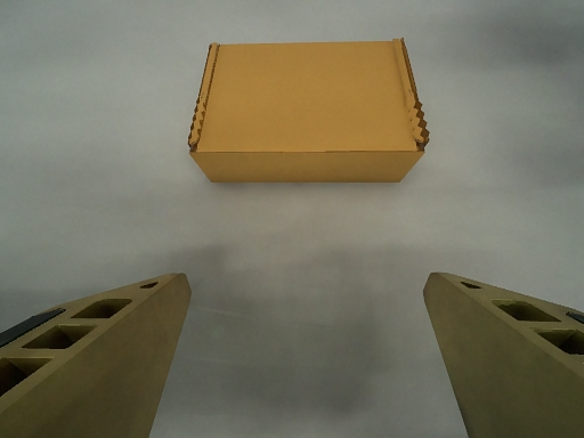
| depth order the orange cardboard box at [367, 118] vs pixel [173, 155] - farther | pixel [173, 155] |
| pixel [488, 43]/pixel [365, 129] closer to camera | pixel [365, 129] |
| distance the orange cardboard box at [367, 118] to pixel [365, 129] | 1.0 centimetres |
| proximity winner pixel [75, 138] vs pixel [202, 164] | pixel [202, 164] |
| pixel [48, 24] depth value | 27.3 centimetres |
| depth to pixel [112, 292] | 7.5 centimetres |
